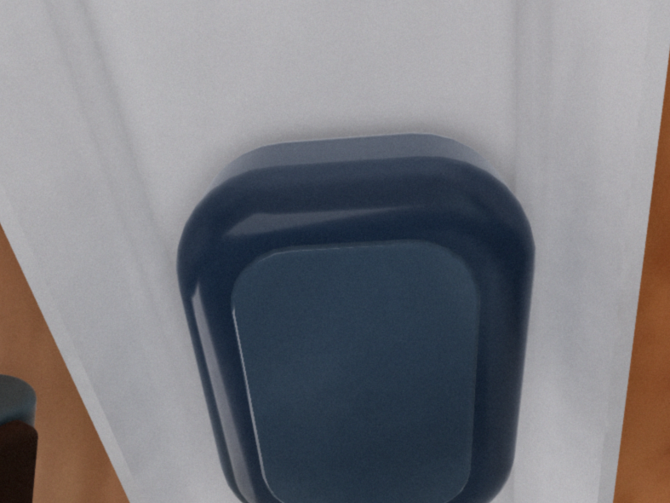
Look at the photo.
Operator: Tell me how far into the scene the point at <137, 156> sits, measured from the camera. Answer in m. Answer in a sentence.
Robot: In this image, the depth of the point at <137, 156> is roughly 0.089 m.
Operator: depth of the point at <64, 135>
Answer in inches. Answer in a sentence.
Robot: From where the picture was taken, the point at <64, 135> is about 3.1 in away.
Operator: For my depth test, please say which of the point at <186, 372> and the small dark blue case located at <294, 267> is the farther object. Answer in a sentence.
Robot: Comparing how far the point at <186, 372> and the small dark blue case located at <294, 267> are from the camera, the farther is the point at <186, 372>.
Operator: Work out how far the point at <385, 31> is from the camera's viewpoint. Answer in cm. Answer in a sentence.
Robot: From the viewpoint of this photo, the point at <385, 31> is 8.0 cm away.
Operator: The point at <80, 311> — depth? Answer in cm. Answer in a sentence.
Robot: The estimated depth of the point at <80, 311> from the camera is 7.9 cm.
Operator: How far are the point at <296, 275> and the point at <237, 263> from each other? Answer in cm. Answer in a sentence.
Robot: The vector from the point at <296, 275> to the point at <237, 263> has a length of 0.7 cm.
